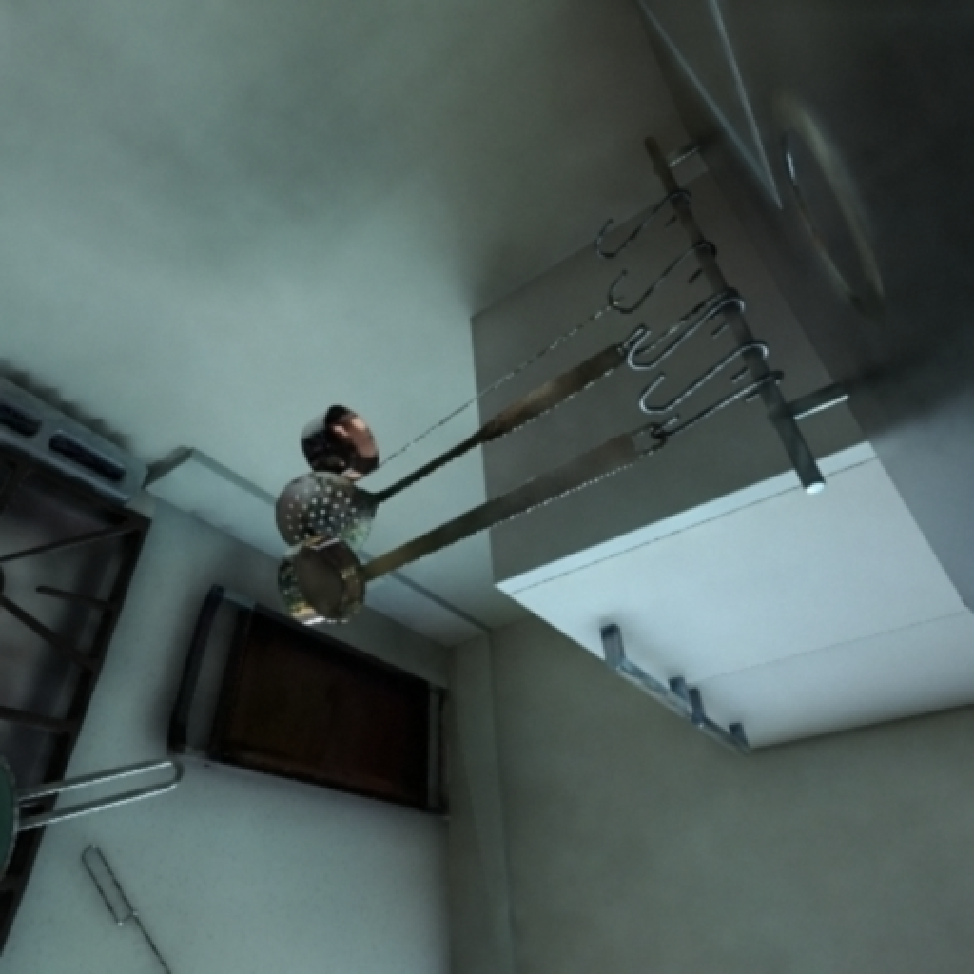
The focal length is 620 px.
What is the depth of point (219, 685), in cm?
80.7
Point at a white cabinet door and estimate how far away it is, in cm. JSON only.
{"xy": [858, 674], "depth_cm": 66.2}
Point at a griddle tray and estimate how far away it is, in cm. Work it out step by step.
Position in the image: (322, 708)
Edge pixels: (303, 789), (344, 641)
Size in the image = sqrt((344 - 303)**2 + (789 - 641)**2) = 154 px
Actual size ~ 22.5 cm
Depth = focal length * actual size / size in the image = 620 * 22.5 / 154 = 90.6 cm
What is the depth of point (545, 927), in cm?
91.7
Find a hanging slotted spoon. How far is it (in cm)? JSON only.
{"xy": [594, 371], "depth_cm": 40.5}
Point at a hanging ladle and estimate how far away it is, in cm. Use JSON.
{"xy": [307, 579], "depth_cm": 45.3}
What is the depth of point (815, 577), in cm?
48.5
